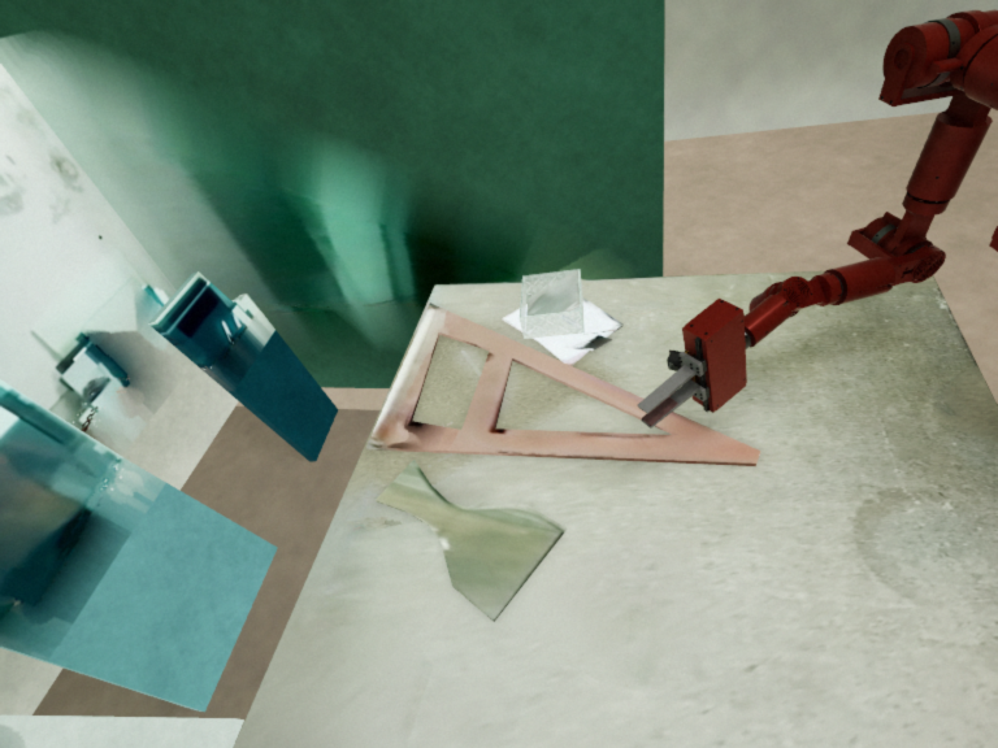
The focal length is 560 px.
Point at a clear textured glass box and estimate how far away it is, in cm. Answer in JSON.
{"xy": [556, 329], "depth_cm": 120.0}
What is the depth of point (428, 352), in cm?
125.7
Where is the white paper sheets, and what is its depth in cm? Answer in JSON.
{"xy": [581, 343], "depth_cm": 117.6}
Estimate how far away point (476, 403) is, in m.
1.121
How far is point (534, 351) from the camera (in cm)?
119.0
